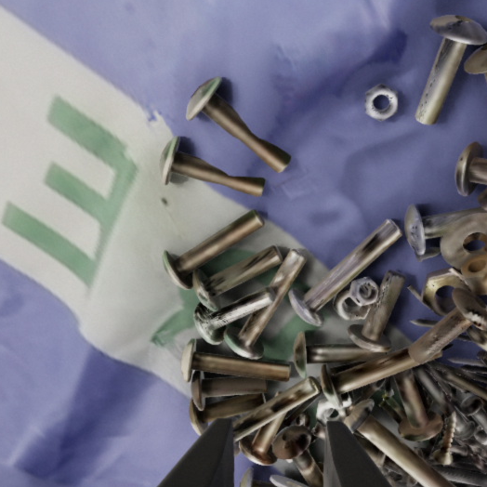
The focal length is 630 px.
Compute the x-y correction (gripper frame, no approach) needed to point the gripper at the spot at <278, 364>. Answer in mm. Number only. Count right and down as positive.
(-1, 25)
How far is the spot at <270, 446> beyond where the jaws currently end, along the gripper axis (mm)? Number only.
60
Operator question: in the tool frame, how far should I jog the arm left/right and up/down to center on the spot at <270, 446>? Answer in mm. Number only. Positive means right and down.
(-3, 55)
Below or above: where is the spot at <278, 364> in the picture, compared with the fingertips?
Above.
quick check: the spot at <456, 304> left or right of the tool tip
right
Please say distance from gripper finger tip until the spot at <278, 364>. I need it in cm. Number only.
6.5
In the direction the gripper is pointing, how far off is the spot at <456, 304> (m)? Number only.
0.043
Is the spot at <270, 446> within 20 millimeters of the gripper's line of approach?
No.
